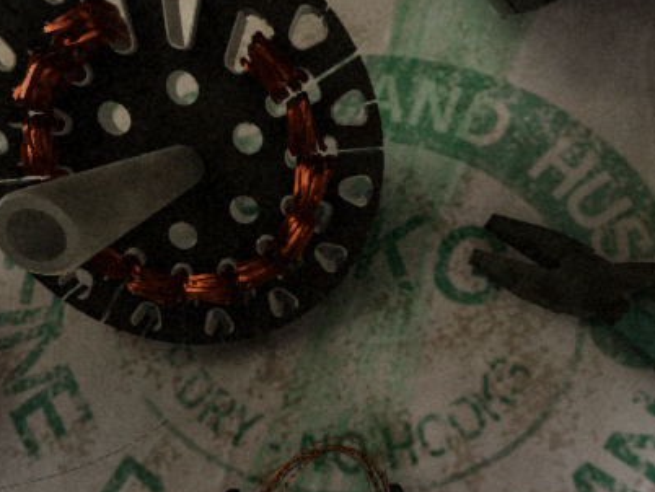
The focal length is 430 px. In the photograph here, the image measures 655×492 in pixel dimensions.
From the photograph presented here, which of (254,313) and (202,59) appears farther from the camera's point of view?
(254,313)

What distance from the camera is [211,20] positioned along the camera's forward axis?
0.128 meters

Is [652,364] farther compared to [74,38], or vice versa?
[652,364]

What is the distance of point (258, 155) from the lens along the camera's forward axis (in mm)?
138

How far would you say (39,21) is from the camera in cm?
12.7

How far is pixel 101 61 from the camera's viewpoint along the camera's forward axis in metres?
0.130

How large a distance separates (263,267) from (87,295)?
0.060 metres

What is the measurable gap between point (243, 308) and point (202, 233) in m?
0.029

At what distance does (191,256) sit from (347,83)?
73mm

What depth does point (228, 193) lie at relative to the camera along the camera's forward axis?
141 mm

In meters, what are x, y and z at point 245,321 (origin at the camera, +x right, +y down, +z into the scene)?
(-0.029, 0.028, 0.154)

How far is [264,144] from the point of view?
137 mm

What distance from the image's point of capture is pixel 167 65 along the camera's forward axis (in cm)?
13.1

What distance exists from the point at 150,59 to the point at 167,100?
0.035 feet

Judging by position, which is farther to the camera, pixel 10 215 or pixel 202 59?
pixel 202 59

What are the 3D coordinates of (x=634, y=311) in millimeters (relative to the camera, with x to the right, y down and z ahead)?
(108, 23, 144)

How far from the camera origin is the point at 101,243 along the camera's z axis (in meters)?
0.070
